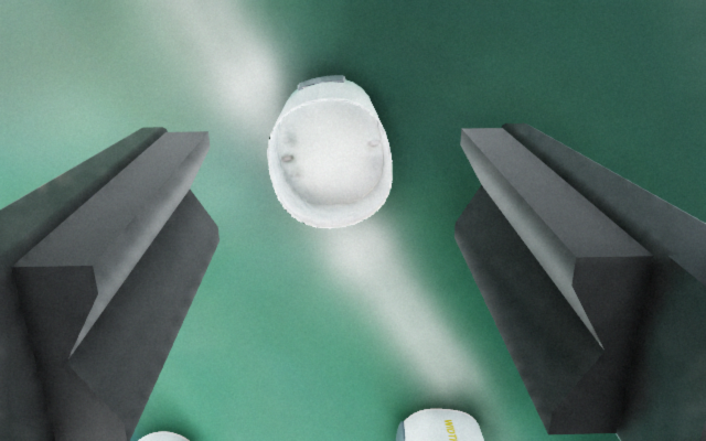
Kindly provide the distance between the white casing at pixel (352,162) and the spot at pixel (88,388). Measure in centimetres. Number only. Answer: 9.2
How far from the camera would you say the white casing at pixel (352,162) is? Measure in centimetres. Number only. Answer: 14.1
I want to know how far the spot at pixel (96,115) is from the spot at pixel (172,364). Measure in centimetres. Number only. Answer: 8.3
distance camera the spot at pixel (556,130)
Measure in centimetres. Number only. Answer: 16.3
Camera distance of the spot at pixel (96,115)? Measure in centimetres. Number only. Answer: 15.8
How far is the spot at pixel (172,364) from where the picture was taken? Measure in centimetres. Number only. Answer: 18.8
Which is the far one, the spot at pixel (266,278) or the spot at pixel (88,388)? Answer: spot at pixel (266,278)
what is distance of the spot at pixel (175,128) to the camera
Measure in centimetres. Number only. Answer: 16.0
